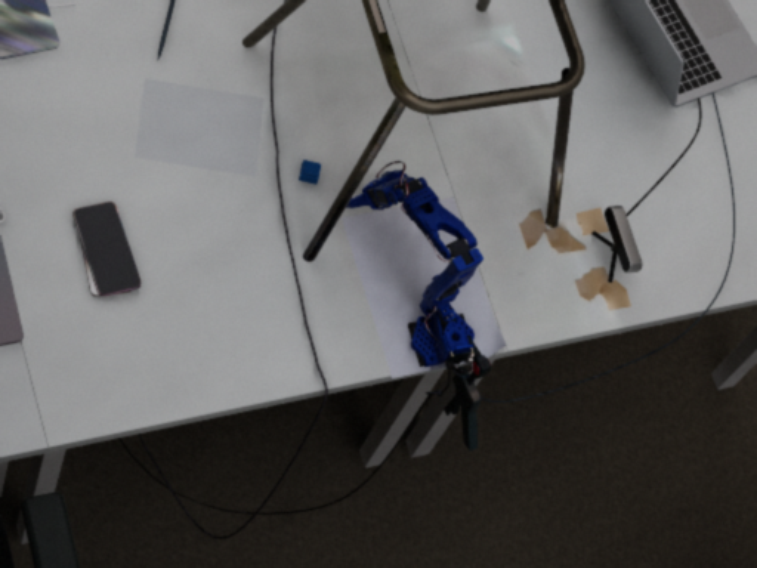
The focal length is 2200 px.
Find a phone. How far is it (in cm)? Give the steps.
Location: (120, 261)
Endpoints: (85, 255), (128, 241)
Apparent size = √((128 - 85)² + (255 - 241)²) = 45 px
Actual size ≈ 7.5 cm
Distance = focal length · actual size / apparent size = 2200 · 7.5 / 45 = 366.7 cm
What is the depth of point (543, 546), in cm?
442.8
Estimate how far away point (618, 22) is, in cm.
409.0
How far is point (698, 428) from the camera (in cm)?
461.7
